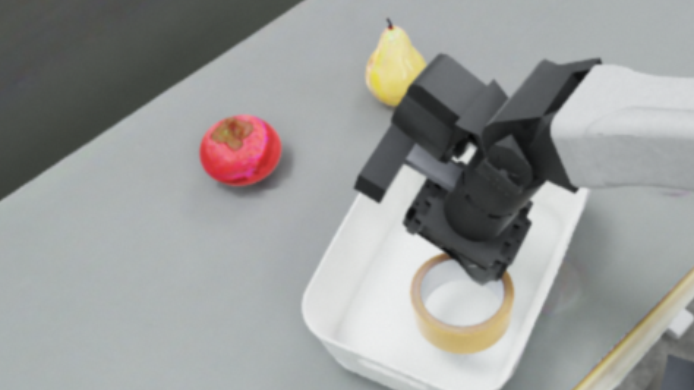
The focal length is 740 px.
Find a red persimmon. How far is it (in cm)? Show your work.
Location: (234, 156)
Opposite edges: (199, 150), (280, 150)
Size in the image = 280 − 199 = 81 px
True size ≈ 8.7 cm
Distance from the camera = focal length × true size ÷ size in the image = 740 × 8.7 ÷ 81 = 79.5 cm
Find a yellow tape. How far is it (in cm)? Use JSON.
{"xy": [488, 336], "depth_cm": 68.7}
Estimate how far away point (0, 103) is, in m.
1.496
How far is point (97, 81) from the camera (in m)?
1.634
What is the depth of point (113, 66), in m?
1.642
